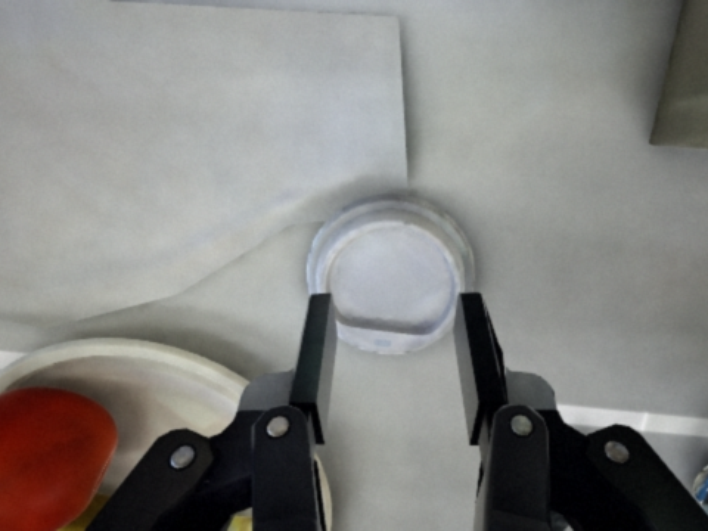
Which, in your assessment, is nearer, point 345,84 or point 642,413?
point 345,84

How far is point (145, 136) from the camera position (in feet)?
0.78

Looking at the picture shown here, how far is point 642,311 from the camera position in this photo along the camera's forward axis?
24.0 cm

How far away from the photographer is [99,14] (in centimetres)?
22.1

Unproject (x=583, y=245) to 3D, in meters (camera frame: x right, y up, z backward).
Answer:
(0.123, 0.011, -0.233)

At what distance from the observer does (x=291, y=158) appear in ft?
0.76

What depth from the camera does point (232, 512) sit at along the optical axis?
0.339 ft

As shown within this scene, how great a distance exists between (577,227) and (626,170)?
0.120 feet

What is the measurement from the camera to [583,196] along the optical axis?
8.86 inches

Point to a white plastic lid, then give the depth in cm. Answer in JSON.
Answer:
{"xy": [404, 301], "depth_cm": 23.7}

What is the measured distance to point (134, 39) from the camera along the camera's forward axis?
22.3 centimetres

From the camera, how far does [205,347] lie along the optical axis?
0.27m

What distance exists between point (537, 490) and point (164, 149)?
0.23 meters

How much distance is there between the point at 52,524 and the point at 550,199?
304mm

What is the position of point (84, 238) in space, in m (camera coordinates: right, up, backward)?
(-0.144, 0.015, -0.257)

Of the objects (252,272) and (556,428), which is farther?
(252,272)

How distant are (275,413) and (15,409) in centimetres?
21.4

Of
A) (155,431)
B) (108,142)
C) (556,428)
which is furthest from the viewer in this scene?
(155,431)
